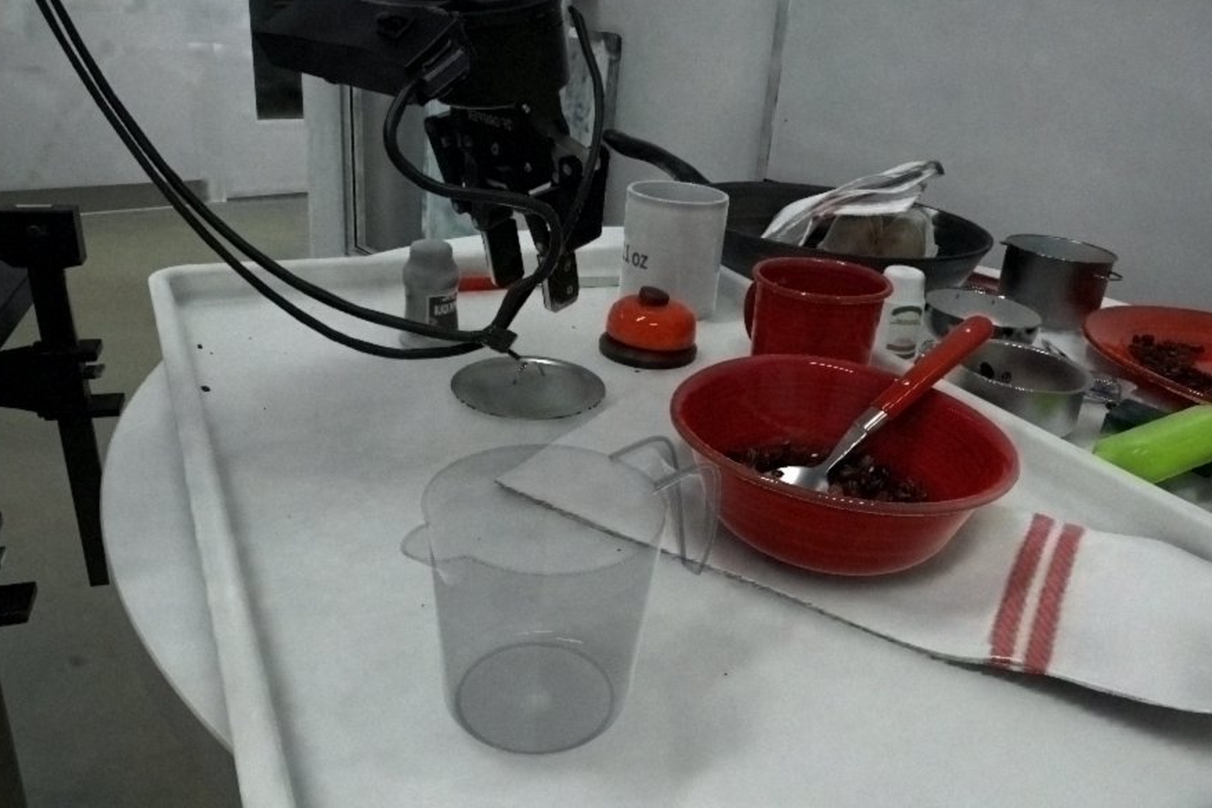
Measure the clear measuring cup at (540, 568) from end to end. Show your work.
True span ~ 10.4 cm
Opposite edges: (454, 722), (606, 453)
Apparent span = sqrt((606 - 454)**2 + (722 - 453)**2) = 309 px
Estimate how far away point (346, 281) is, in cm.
71.3
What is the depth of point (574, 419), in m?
0.55
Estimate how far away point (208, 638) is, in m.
0.35
